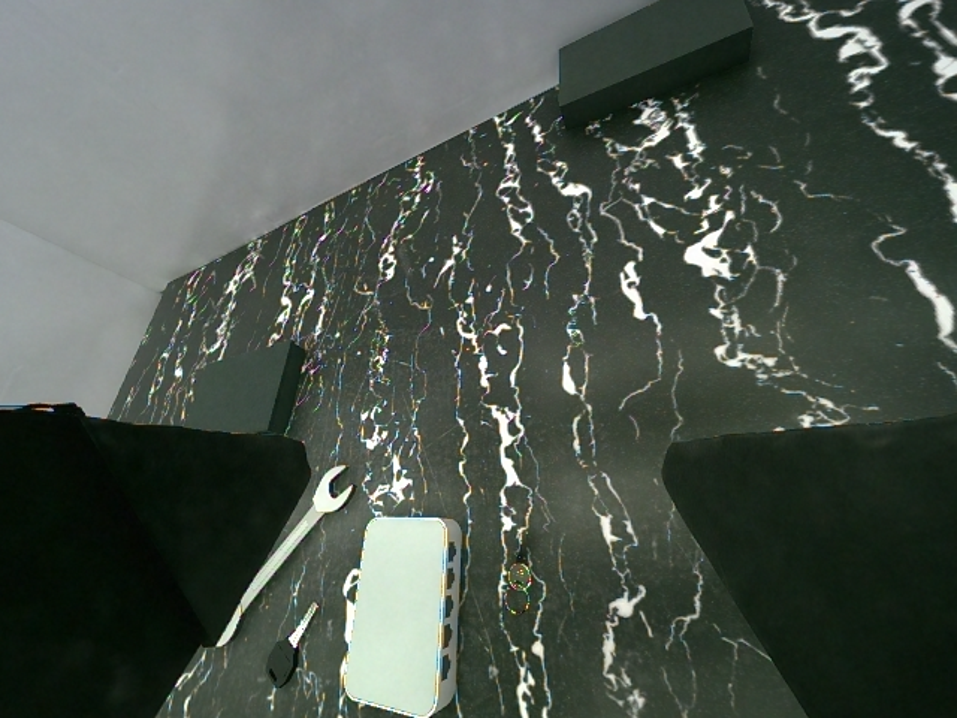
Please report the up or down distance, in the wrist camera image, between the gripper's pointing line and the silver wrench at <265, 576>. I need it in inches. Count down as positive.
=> +10.2
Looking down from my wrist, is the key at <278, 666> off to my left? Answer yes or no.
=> yes
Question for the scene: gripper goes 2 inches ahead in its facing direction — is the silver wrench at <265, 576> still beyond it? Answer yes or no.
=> yes
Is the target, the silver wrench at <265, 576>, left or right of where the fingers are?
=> left
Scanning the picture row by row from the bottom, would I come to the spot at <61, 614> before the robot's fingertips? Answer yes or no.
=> yes
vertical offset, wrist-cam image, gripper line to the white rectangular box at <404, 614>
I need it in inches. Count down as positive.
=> +7.7
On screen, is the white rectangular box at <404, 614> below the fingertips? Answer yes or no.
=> yes
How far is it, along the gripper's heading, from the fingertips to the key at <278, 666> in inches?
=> 2.8
